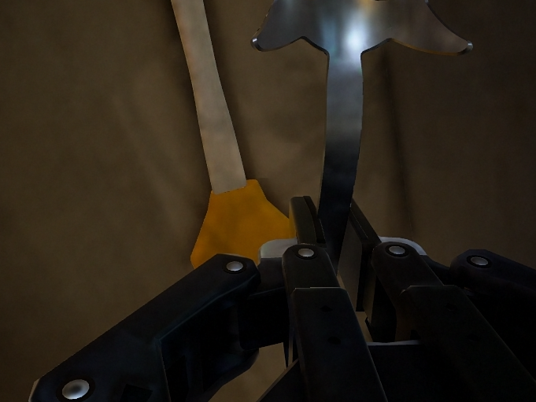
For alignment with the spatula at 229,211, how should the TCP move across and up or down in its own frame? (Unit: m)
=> 0.032 m left; 0.036 m down
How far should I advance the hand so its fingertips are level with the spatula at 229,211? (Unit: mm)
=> 92 mm
